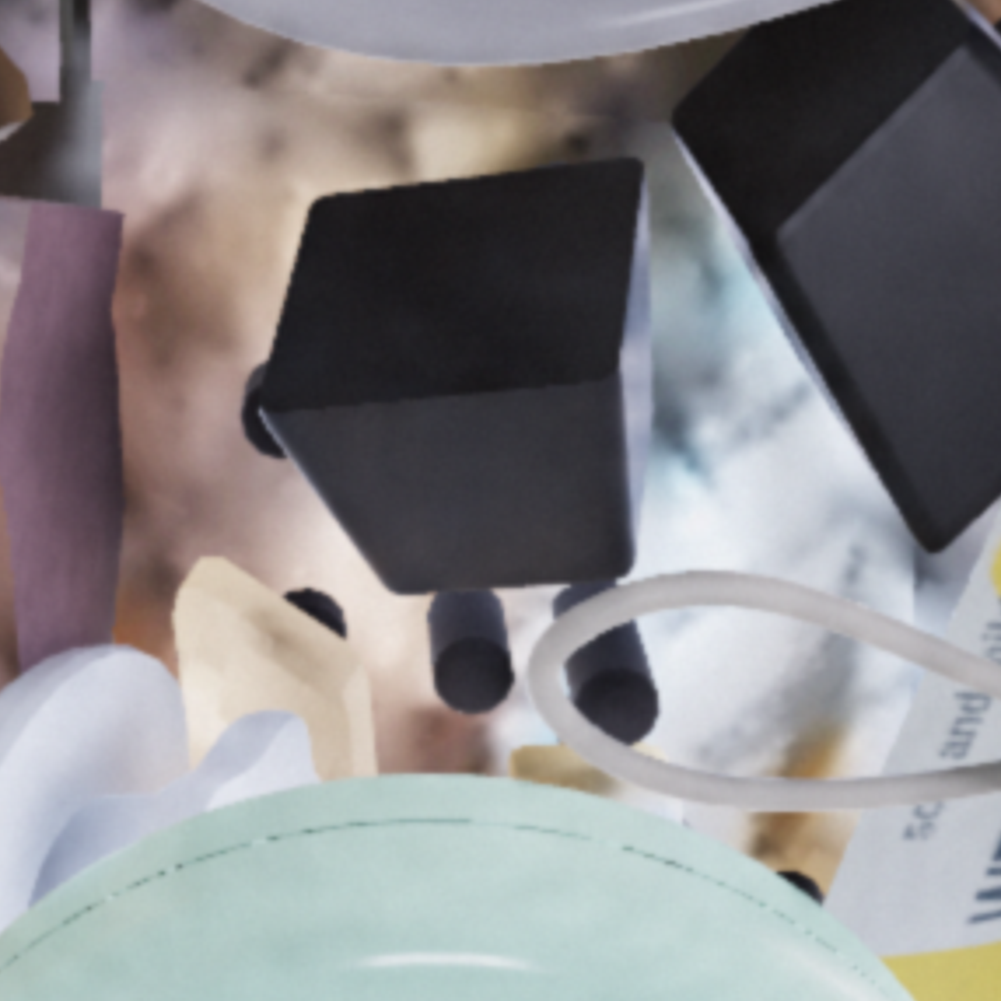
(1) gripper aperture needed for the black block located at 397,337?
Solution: 29 mm
